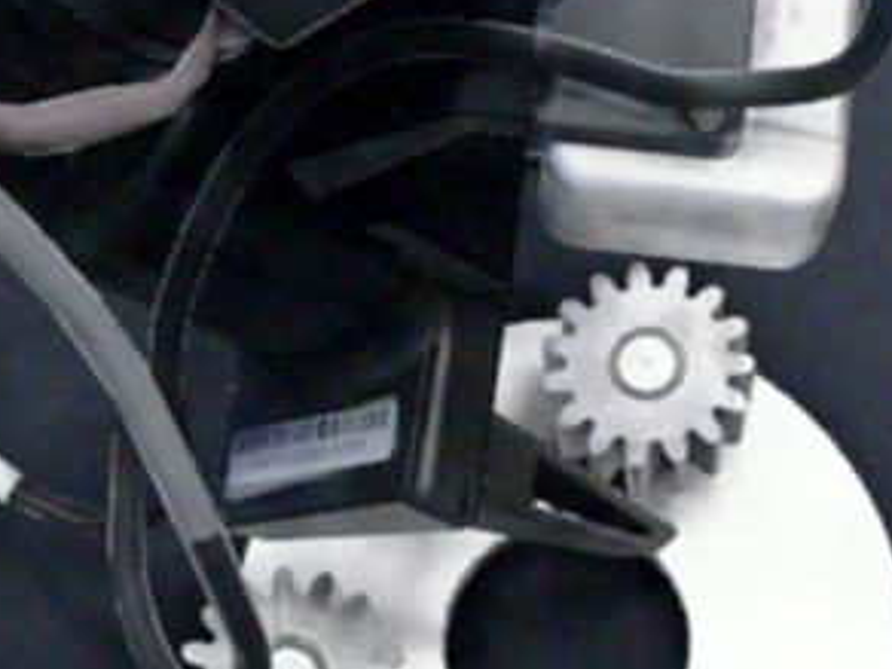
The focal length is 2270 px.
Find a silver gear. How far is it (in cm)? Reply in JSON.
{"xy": [704, 410], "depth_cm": 44.0}
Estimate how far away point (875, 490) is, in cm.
46.9
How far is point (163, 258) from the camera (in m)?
0.341
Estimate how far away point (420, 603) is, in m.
0.459
